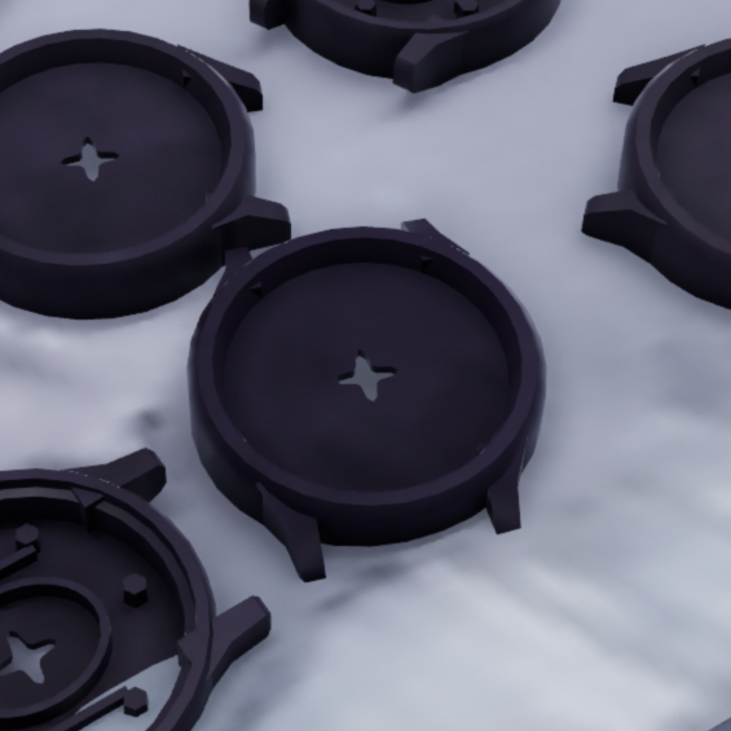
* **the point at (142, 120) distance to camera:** 32.0 cm.
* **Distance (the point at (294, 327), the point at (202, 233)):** 2.0 cm.
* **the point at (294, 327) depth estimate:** 29.8 cm.
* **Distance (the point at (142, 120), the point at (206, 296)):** 3.0 cm.
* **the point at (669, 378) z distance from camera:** 30.2 cm.
